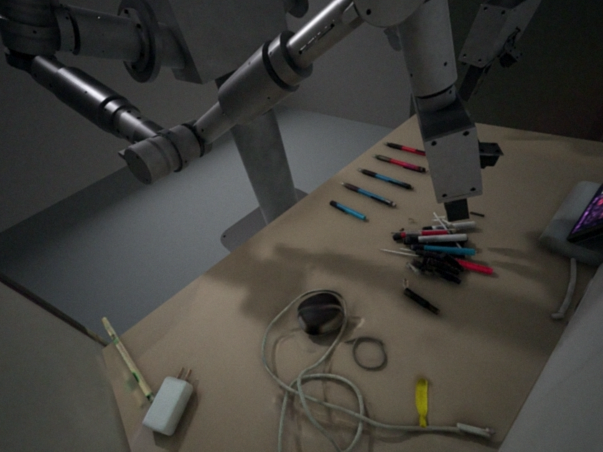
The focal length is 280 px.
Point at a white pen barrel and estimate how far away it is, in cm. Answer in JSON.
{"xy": [443, 238], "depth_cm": 43.7}
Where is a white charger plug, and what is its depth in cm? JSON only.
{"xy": [164, 407], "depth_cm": 35.2}
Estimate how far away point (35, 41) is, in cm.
48.4
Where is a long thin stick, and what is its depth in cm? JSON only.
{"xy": [110, 331], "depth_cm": 48.1}
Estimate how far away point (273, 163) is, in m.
0.944
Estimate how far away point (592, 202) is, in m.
0.404
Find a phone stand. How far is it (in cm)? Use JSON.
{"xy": [598, 254], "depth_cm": 36.2}
